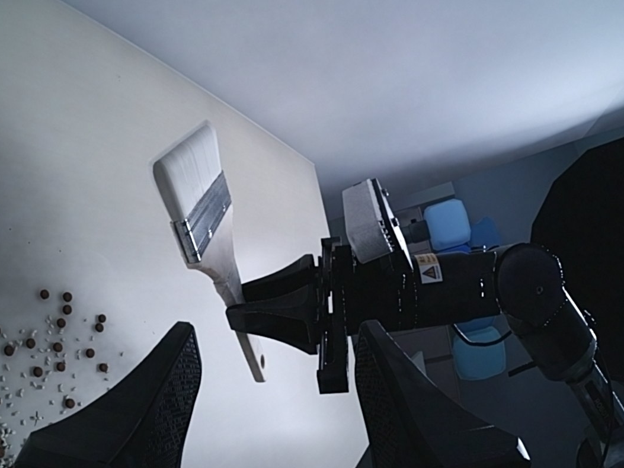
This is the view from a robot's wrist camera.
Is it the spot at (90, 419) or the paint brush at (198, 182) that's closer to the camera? spot at (90, 419)
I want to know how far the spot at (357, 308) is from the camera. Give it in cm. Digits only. 27
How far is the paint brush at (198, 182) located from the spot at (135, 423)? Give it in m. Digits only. 0.19
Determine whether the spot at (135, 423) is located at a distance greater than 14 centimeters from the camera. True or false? False.
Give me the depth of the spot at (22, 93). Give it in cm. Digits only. 24
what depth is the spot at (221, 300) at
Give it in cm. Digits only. 44
